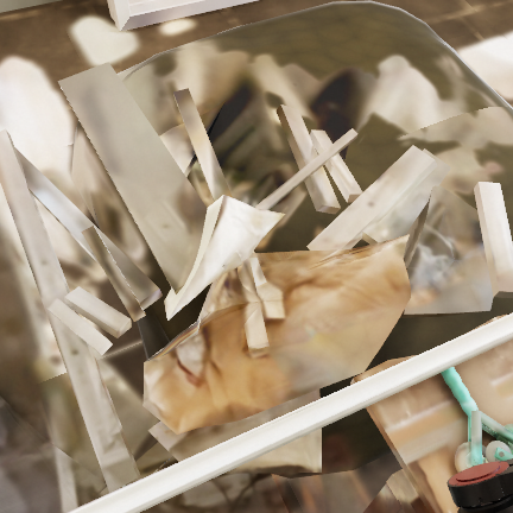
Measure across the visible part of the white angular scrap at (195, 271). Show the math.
Physical span ~ 26.9 cm
Opposite edges: (165, 308), (250, 205)
Span in pixels = sqrt((250 - 165)**2 + (308 - 205)**2) = 134 px
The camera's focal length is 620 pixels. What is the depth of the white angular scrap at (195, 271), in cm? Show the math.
Depth = focal length * physical span / span in pixels = 620 * 26.9 / 134 = 124.5 cm
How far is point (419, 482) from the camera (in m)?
0.767
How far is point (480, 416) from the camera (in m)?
0.806
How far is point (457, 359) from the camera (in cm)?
83.2
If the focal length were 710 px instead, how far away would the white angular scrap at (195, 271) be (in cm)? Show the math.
Depth = focal length * physical span / span in pixels = 710 * 26.9 / 134 = 142.5 cm
